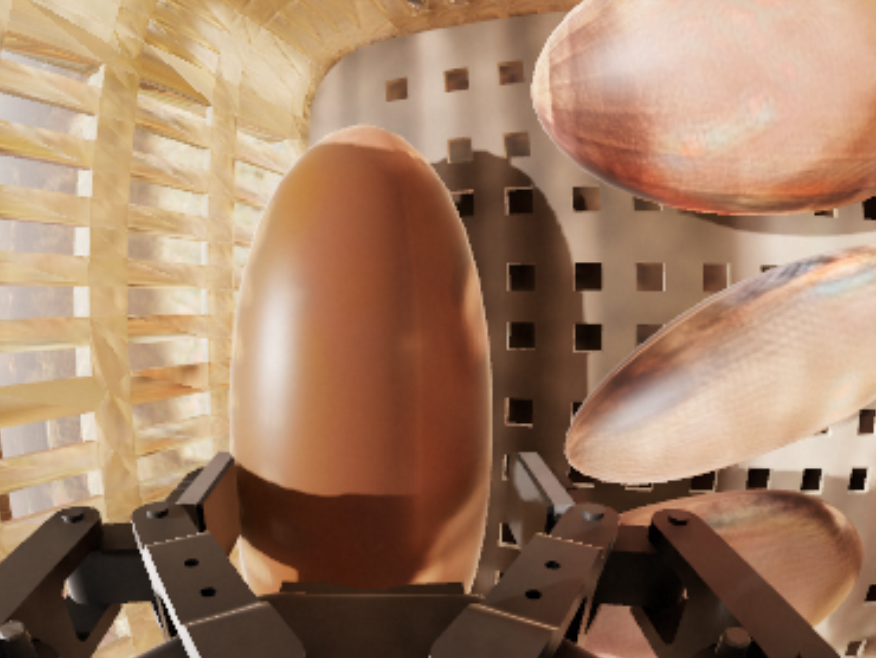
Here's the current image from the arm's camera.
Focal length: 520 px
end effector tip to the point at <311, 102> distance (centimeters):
14
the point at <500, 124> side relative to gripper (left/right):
right
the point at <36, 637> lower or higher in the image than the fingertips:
lower
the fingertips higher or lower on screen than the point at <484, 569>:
higher
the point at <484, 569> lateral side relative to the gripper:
right
